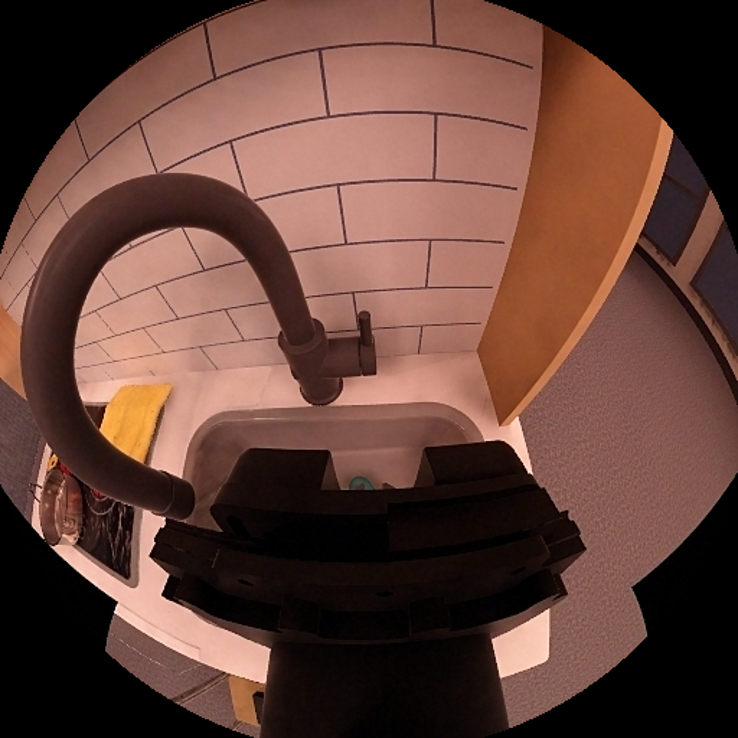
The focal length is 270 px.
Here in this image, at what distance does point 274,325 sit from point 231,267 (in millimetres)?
59

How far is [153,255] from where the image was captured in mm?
128

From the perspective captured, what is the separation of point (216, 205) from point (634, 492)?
4.354 feet

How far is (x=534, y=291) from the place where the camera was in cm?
12.6

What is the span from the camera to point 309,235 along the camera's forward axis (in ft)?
0.448

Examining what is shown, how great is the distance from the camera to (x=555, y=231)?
3.72 inches

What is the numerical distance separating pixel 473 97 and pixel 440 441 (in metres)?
0.241

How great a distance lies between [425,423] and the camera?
20.3 centimetres

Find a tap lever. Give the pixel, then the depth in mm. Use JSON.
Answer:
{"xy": [366, 371], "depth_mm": 178}

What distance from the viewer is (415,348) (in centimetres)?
22.5

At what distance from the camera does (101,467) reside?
52 mm

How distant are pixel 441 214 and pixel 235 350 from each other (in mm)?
196

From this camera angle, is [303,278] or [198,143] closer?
[198,143]

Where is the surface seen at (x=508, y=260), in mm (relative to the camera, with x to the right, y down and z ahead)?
(92, -72, 149)

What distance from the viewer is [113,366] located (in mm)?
224

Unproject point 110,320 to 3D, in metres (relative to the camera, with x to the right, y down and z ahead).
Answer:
(-0.248, -0.046, 0.166)

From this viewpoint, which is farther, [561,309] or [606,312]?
[606,312]

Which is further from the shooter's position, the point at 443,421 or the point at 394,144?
the point at 443,421
